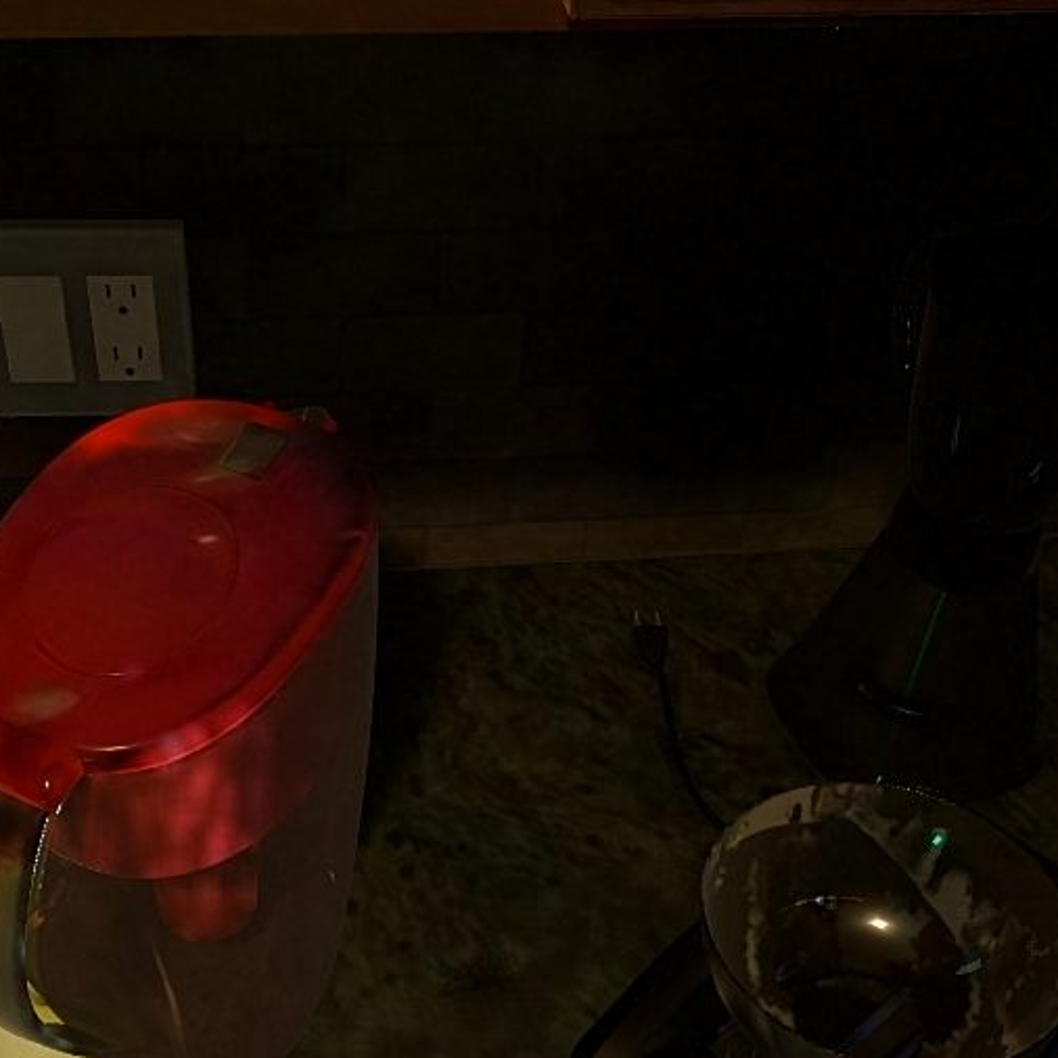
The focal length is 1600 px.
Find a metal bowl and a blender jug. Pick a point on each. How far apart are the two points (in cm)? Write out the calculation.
Metal bowl: at (967, 893), depth ≈ 55.9 cm
Blender jug: at (1002, 385), depth ≈ 71.3 cm
Offset across the image ≈ 20.7 cm
Depth offset = 71.3 - 55.9 = 15.4 cm
Total distance = √(offset across the image² + depth offset²) = √(20.7² + 15.4²) = 25.8 cm
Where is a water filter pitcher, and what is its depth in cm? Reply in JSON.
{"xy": [162, 960], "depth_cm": 62.2}
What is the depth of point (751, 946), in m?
0.561
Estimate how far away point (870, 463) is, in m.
0.983
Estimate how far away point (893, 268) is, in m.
0.891
